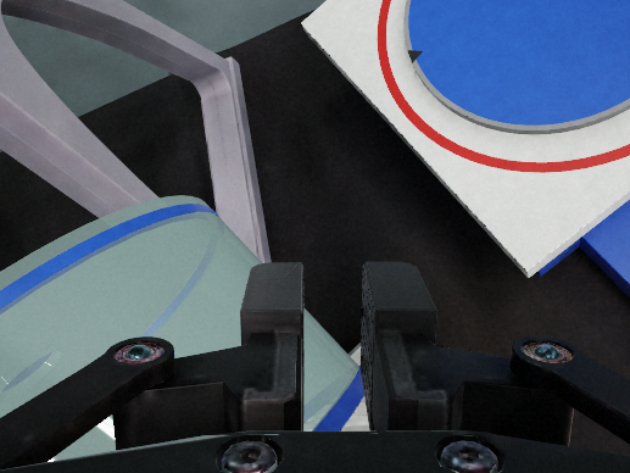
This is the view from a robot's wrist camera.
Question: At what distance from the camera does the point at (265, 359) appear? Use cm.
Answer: 7.4

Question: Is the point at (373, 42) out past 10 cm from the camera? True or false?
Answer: True.

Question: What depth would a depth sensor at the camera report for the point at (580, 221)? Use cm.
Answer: 22.5

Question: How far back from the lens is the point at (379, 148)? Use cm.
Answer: 36.9

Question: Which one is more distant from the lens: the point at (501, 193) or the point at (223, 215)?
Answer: point at (223, 215)

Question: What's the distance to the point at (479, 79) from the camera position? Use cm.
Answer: 24.7

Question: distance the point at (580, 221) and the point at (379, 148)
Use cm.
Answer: 16.1

